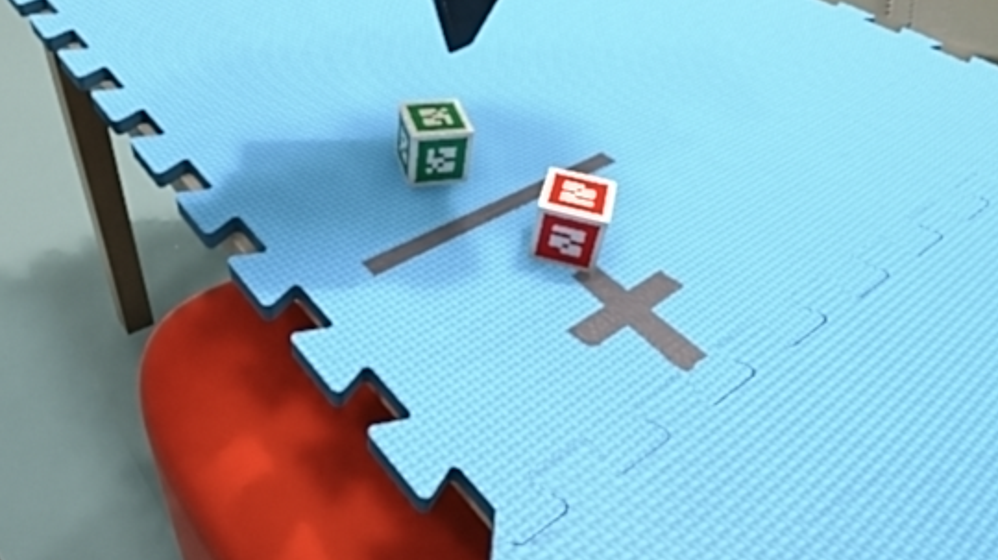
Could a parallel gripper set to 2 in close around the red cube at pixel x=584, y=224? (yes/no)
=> yes
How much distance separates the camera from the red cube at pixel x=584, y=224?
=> 13.8 in
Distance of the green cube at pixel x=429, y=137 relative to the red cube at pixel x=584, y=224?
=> 3.7 in
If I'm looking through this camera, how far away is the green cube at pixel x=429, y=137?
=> 15.3 in
